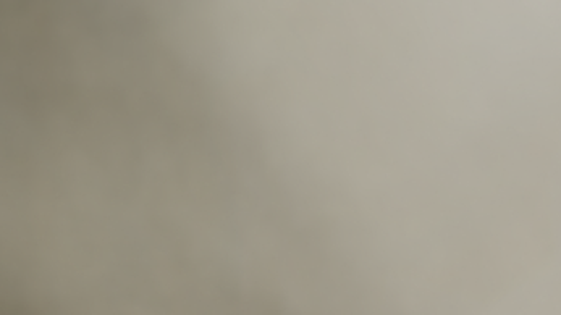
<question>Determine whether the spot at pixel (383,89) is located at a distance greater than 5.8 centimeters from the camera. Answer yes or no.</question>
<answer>yes</answer>
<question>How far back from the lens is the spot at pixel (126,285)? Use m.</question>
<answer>Somewhere near 0.093 meters.</answer>
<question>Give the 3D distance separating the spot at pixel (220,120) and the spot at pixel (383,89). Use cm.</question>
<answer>Roughly 1.5 centimeters in a straight line.</answer>
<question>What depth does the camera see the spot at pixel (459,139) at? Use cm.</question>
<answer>Somewhere near 9.5 centimeters.</answer>
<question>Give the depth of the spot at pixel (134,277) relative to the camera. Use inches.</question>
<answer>That's 3.7 inches.</answer>
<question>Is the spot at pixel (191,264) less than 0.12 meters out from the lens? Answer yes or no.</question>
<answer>yes</answer>
